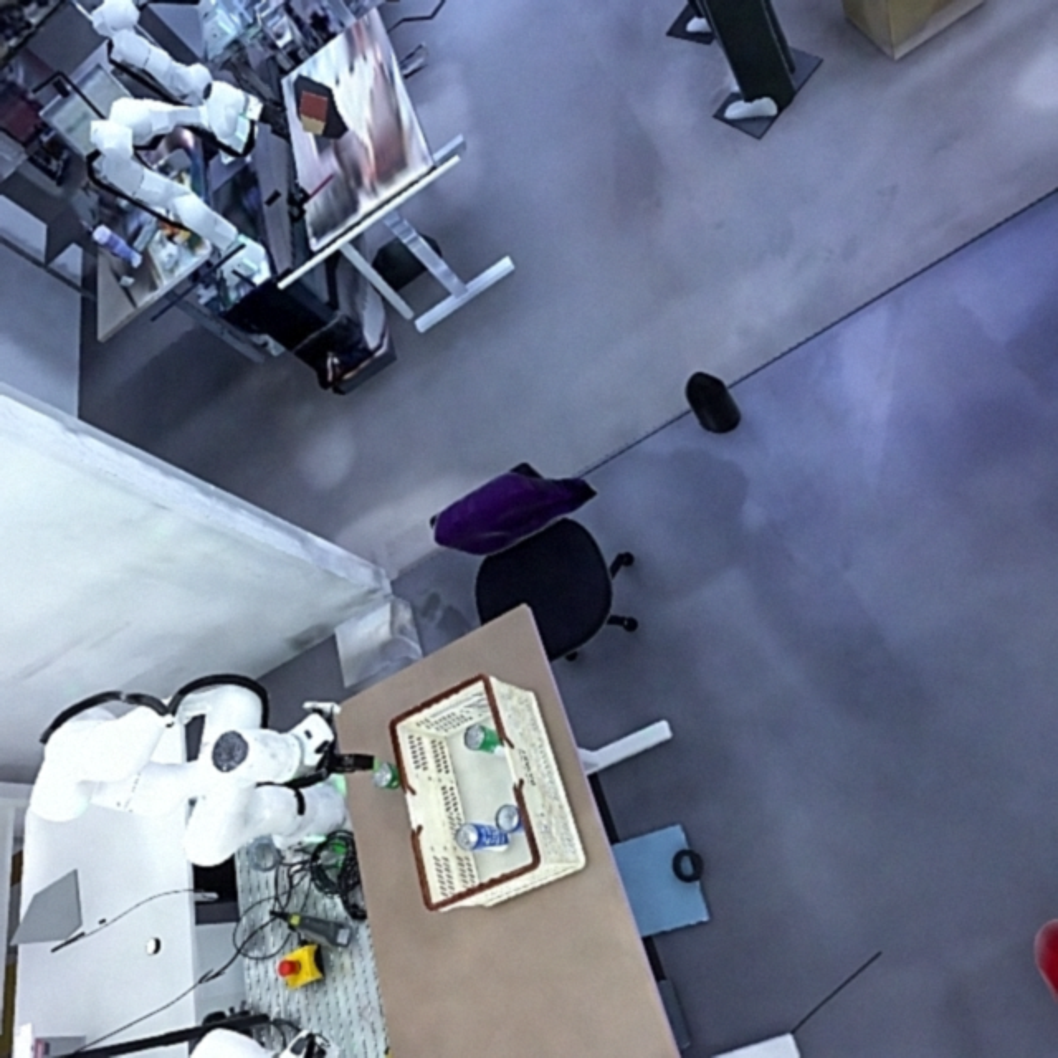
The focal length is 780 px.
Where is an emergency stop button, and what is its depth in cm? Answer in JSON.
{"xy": [295, 964], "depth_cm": 183.3}
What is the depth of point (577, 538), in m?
2.31
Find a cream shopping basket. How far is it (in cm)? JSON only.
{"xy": [536, 860], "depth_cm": 137.2}
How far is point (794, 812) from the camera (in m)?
2.19
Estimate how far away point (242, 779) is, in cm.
133.5
